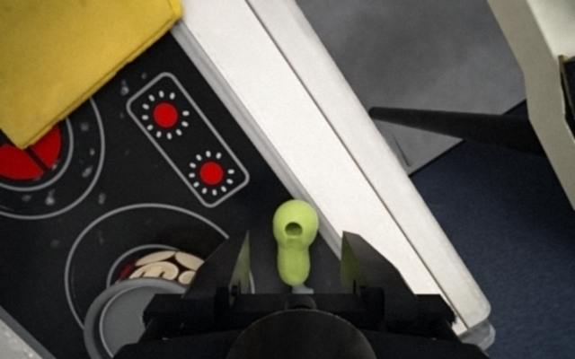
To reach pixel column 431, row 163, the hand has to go right.
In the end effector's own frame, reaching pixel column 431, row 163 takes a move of 22.4 centimeters to the right, 2.4 centimeters down and 35.2 centimeters forward.
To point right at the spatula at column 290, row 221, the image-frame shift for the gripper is up.
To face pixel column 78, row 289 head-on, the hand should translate 12.7 centimeters to the left and 3.7 centimeters down.
